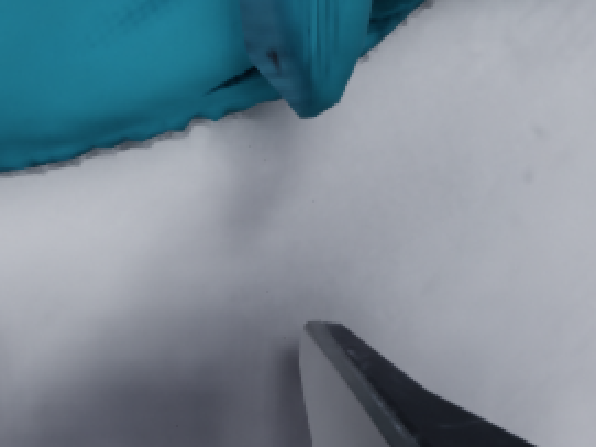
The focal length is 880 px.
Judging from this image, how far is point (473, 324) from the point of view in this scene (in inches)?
6.97

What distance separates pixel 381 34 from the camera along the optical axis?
0.560 ft

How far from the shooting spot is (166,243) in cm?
16.8

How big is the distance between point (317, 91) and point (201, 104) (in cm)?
6.8

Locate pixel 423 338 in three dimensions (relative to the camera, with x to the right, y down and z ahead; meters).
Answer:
(0.023, 0.022, 0.175)

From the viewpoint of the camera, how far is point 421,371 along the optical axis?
0.574 feet

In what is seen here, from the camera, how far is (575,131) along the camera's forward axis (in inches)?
7.13

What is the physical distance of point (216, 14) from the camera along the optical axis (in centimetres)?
16.5

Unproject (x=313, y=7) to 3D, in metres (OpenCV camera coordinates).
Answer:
(0.001, -0.023, 0.096)

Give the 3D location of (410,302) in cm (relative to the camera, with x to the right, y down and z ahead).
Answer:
(2.1, 1.5, 17.5)

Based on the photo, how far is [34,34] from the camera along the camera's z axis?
15.9 centimetres

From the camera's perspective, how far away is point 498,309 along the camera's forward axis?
0.178 metres

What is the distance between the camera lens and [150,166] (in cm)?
16.8
